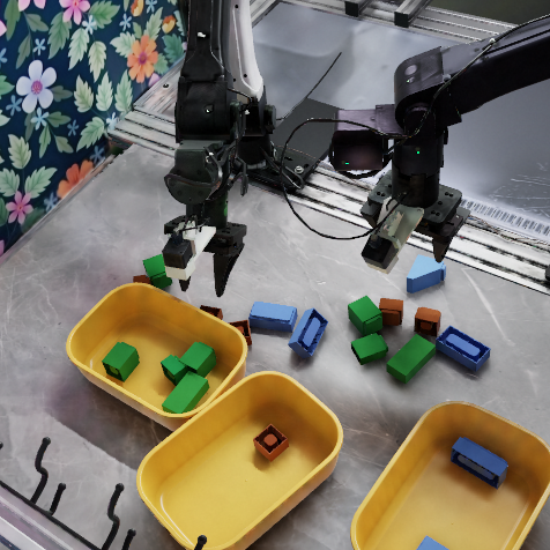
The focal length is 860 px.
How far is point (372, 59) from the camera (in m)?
1.652
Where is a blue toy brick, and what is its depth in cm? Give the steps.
Location: (446, 343)
Edges: (440, 335), (485, 361)
Apparent size = sqrt((485 - 440)^2 + (361 - 335)^2) = 52 px
True size: about 6.9 cm
Distance from the camera = focal length * true size / apparent size = 860 * 6.9 / 52 = 114.1 cm
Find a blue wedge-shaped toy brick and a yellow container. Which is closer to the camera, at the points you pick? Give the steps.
Blue wedge-shaped toy brick: at (428, 273), depth: about 122.9 cm
Yellow container: at (180, 480), depth: about 110.5 cm
Compare the depths: 110.5 < 122.9
Answer: yellow container
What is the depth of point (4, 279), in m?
1.404
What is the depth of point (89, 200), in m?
1.500
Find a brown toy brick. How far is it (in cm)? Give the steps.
Location: (265, 440)
Edges: (260, 432), (281, 452)
Apparent size = sqrt((281 - 260)^2 + (452 - 432)^2) = 29 px
True size: about 3.7 cm
Distance from the camera = focal length * true size / apparent size = 860 * 3.7 / 29 = 109.7 cm
